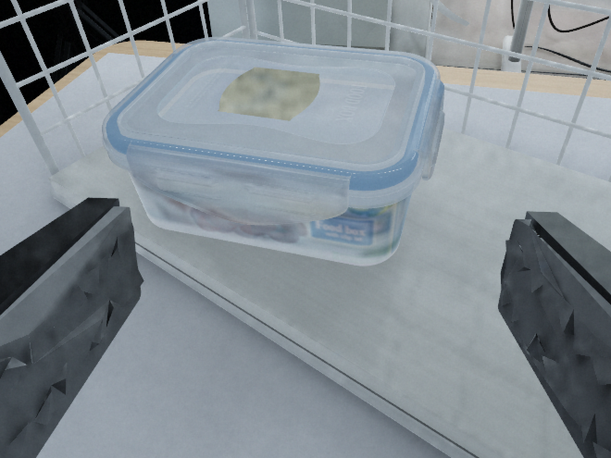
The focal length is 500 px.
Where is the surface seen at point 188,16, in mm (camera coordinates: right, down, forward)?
(-329, -599, 1415)

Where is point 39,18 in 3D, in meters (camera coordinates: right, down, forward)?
(-0.676, -0.536, 1.286)

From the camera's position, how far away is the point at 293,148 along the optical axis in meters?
0.17

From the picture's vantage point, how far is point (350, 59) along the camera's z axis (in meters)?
0.22

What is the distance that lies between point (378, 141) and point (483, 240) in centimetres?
6.7

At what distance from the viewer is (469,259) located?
198 millimetres

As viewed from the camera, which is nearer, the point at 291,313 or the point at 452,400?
the point at 452,400

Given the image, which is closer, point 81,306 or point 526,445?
point 81,306

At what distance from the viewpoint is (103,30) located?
1.10m

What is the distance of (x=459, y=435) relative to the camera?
152mm

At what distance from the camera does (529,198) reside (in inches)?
8.67

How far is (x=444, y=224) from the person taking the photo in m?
0.21

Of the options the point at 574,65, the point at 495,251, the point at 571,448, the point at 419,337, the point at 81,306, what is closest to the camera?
the point at 81,306

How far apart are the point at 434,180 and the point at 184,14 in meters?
1.37

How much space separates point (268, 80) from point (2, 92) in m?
1.37

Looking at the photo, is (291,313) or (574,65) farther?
(574,65)

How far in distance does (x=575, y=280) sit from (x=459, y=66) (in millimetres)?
1640

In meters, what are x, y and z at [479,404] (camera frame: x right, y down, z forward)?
(0.054, 0.055, 0.155)

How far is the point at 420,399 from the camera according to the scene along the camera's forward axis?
0.519 feet

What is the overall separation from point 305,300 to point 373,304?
0.03 meters

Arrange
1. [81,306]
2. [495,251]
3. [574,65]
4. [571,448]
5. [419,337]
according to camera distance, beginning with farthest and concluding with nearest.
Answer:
[574,65], [495,251], [419,337], [571,448], [81,306]

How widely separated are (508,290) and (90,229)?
0.187ft

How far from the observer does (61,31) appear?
3.619 feet
